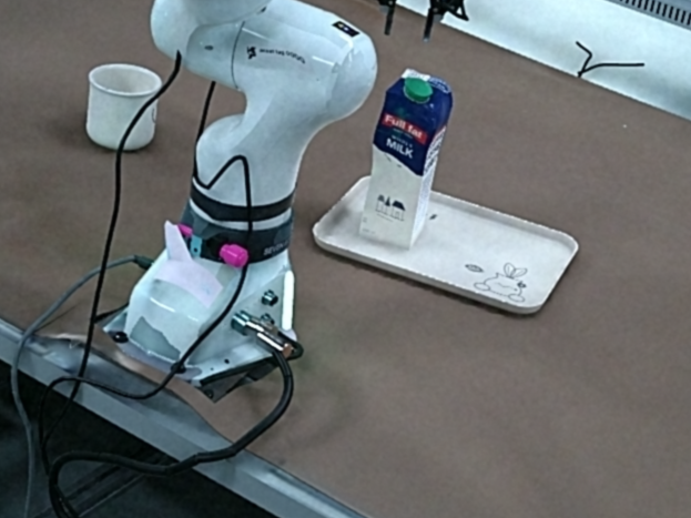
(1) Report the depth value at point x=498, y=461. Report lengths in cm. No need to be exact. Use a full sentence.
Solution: The camera sees point x=498, y=461 at a depth of 176 cm.
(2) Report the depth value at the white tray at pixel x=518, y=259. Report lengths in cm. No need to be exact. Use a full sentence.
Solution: The camera sees the white tray at pixel x=518, y=259 at a depth of 214 cm.
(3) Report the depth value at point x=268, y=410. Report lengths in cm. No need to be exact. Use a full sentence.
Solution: The camera sees point x=268, y=410 at a depth of 178 cm.
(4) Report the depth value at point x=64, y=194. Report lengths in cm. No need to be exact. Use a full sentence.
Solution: The camera sees point x=64, y=194 at a depth of 212 cm.
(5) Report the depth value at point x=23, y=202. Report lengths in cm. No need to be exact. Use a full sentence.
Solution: The camera sees point x=23, y=202 at a depth of 209 cm.
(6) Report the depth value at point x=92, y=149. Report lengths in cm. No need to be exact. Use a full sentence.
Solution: The camera sees point x=92, y=149 at a depth of 224 cm.
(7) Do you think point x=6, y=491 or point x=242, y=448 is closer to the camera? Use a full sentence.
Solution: Between point x=6, y=491 and point x=242, y=448, the lens is nearest to point x=242, y=448.
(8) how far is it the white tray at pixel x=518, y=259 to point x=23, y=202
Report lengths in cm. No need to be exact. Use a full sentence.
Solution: A string stretched from the white tray at pixel x=518, y=259 to point x=23, y=202 would measure 63 cm.
